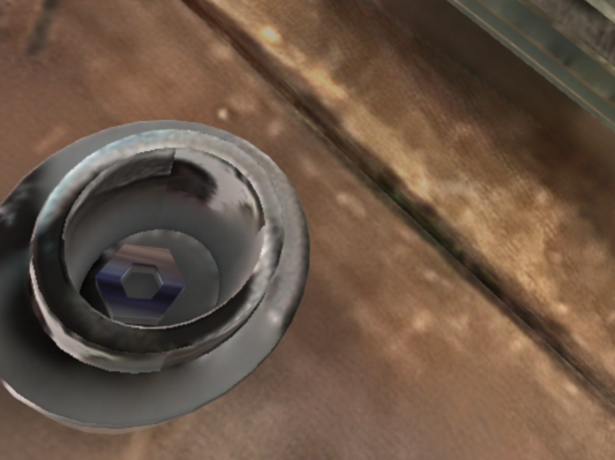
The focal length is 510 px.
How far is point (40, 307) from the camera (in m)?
0.088
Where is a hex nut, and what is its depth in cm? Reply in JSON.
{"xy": [135, 313], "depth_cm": 12.4}
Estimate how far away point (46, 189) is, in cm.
10.3
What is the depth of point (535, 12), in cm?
17.4
